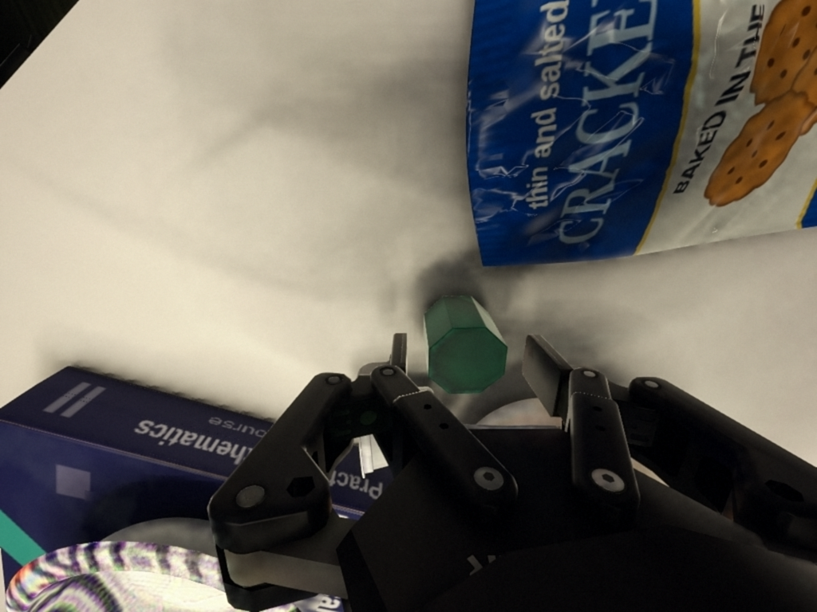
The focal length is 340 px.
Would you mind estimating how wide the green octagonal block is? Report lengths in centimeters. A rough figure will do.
4cm
